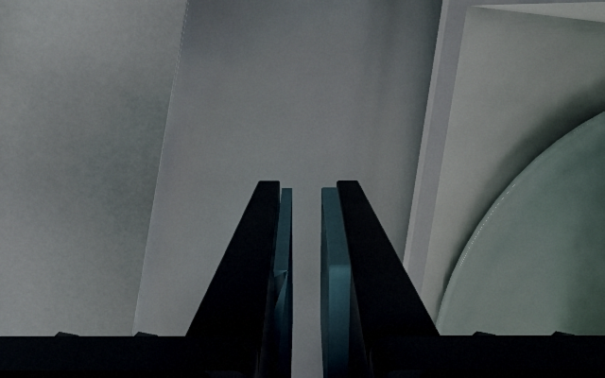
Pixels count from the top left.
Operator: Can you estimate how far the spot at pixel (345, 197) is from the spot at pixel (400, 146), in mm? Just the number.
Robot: 217
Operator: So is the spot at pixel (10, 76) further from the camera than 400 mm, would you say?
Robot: yes
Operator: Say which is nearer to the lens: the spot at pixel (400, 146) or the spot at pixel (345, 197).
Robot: spot at pixel (345, 197)
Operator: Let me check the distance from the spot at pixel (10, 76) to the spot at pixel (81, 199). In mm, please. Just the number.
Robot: 130
